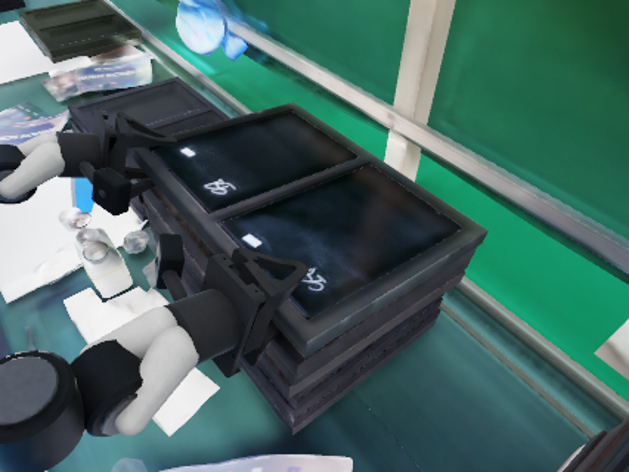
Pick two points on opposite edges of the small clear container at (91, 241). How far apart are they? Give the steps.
Actual size ≈ 16.4 cm
Edges: (73, 207), (119, 292)
Apparent size = sqrt((119 - 73)^2 + (292 - 207)^2) = 97 px
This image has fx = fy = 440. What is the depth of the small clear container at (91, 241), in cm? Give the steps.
Distance from the camera = focal length * actual size / apparent size = 440 * 16.4 / 97 = 74.4 cm
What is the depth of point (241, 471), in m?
0.553
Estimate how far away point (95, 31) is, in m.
1.498
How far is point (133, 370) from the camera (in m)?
0.329
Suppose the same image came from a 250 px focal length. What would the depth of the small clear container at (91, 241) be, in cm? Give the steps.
Distance from the camera = focal length * actual size / apparent size = 250 * 16.4 / 97 = 42.3 cm
